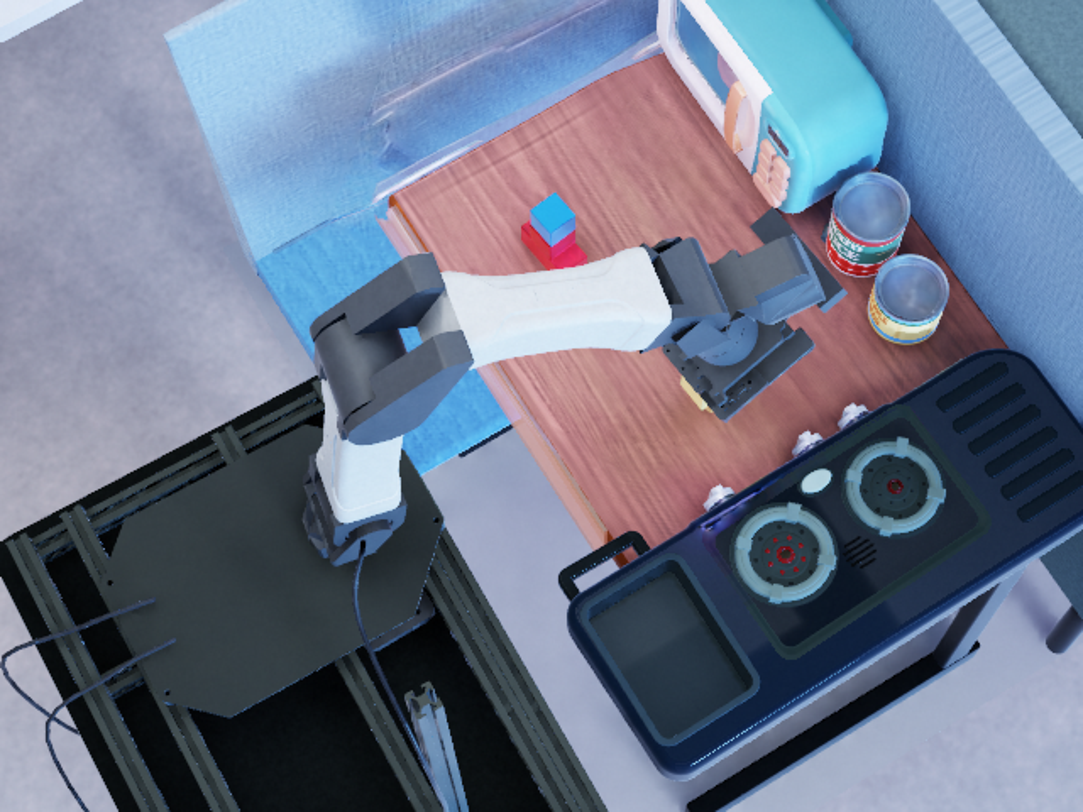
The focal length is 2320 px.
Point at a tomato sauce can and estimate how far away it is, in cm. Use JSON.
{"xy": [874, 200], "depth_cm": 204.8}
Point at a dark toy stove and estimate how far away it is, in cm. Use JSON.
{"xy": [797, 576], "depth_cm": 196.4}
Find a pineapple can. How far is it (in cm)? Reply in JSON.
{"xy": [902, 305], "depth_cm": 203.9}
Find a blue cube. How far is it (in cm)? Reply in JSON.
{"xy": [549, 217], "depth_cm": 202.7}
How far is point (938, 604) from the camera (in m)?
1.954
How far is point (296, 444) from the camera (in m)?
2.025
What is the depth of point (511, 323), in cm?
165.6
